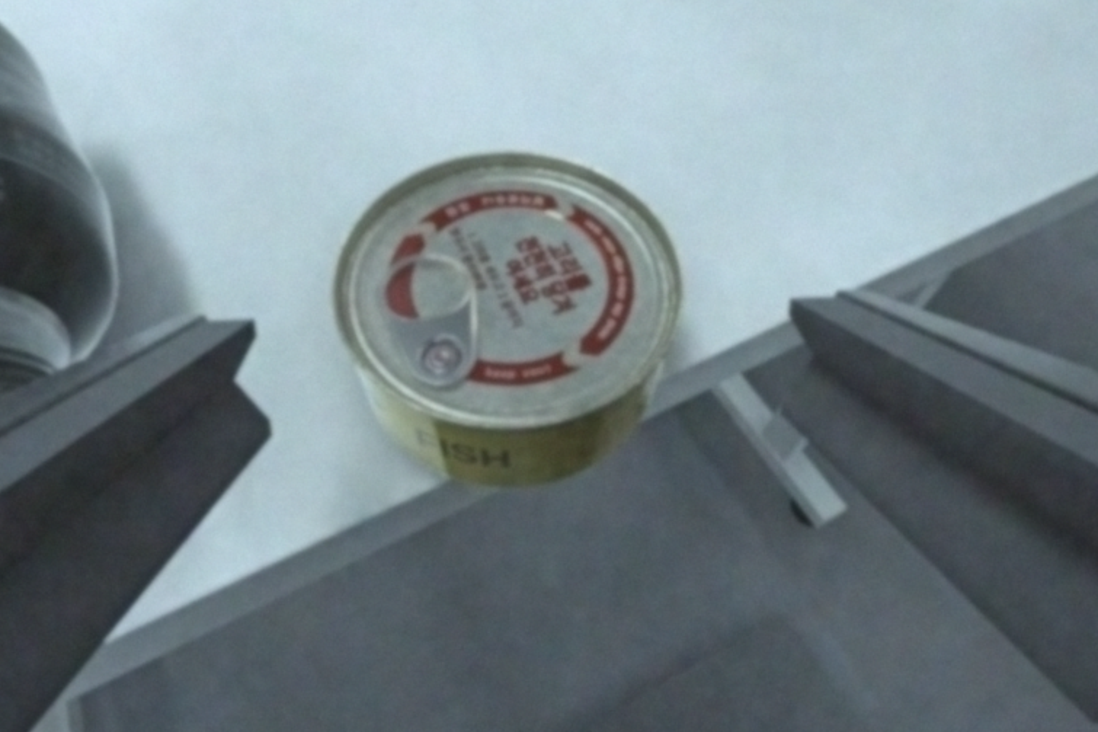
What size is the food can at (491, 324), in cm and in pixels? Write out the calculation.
Real size ≈ 7.6 cm
Endpoints: (363, 382), (674, 242)
Apparent size = sqrt((674 - 363)^2 + (382 - 242)^2) = 341 px
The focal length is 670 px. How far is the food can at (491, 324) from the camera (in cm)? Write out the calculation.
Distance from the camera = focal length * real size / apparent size = 670 * 7.6 / 341 = 14.9 cm
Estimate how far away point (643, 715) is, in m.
0.790
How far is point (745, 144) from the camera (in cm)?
21.7
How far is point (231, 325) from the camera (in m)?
0.098
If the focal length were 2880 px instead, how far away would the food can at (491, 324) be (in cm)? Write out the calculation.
Distance from the camera = focal length * real size / apparent size = 2880 * 7.6 / 341 = 64.2 cm
